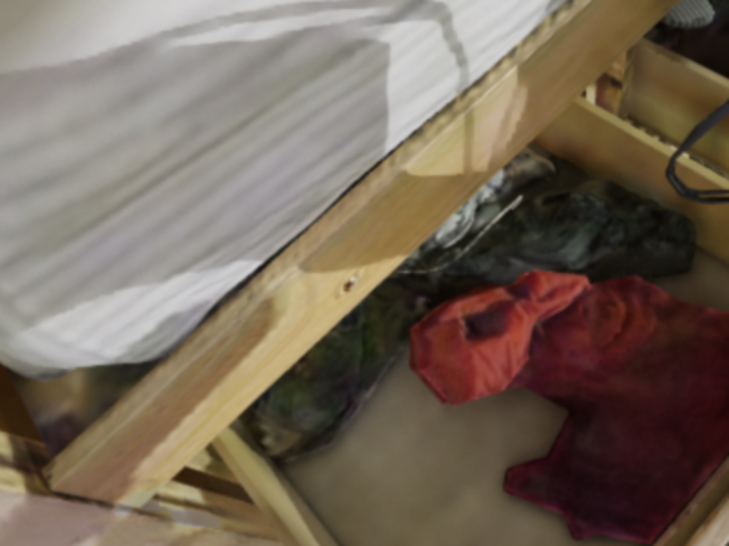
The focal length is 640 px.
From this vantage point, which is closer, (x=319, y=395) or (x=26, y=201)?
(x=26, y=201)

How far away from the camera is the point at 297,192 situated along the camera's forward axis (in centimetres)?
45.4

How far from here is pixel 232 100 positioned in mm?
362

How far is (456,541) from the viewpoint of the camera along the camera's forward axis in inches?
28.46

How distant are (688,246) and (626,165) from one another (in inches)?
4.92

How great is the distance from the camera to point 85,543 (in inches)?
20.52

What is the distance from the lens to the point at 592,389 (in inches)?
26.98

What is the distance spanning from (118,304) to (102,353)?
0.047m

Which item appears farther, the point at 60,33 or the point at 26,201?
the point at 26,201

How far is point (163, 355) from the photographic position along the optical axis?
1.583 feet

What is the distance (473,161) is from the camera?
0.556 m

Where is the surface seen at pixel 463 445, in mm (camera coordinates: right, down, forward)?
(119, 205, 765)

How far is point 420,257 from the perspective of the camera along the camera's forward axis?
0.818 m

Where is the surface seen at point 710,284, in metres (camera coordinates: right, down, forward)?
(0.420, 0.014, 0.765)

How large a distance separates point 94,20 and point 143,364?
0.275 meters

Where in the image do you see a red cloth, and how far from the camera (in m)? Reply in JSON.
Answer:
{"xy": [635, 470], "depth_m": 0.675}

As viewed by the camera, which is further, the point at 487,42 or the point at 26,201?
the point at 487,42

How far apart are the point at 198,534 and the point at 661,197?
0.646 metres
